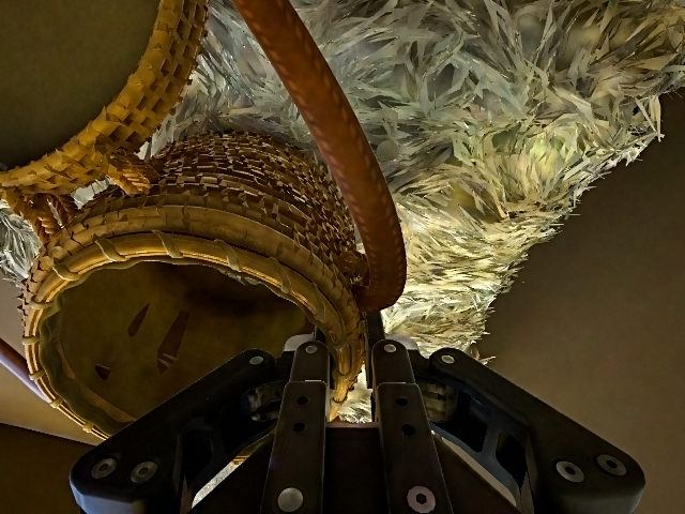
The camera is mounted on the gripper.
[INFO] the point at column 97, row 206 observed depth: 12.1 centimetres.
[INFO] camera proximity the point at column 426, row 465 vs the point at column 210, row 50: The point at column 426, row 465.
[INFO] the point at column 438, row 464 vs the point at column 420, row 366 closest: The point at column 438, row 464.
